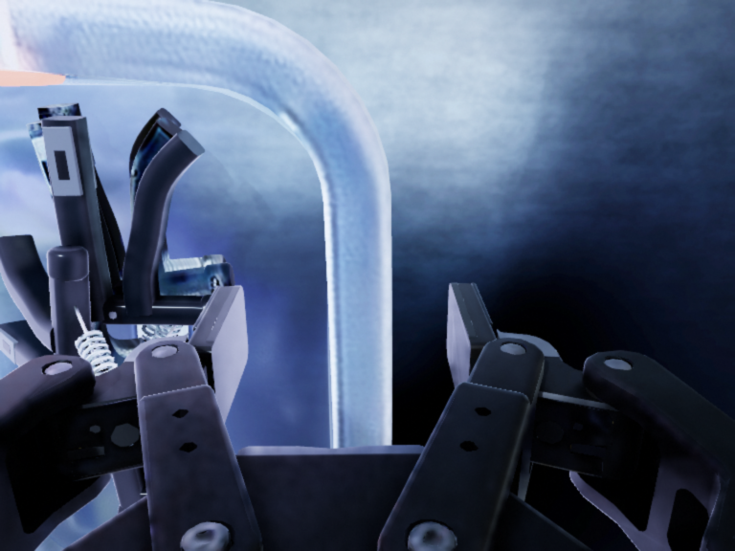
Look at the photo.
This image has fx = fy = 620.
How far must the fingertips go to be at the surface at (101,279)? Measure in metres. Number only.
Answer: 0.201
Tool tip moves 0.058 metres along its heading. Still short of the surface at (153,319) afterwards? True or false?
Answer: True
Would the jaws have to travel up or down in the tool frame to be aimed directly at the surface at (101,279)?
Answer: down
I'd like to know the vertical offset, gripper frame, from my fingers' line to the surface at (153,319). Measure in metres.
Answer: 0.066 down
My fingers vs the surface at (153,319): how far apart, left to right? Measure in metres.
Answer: 0.107 left
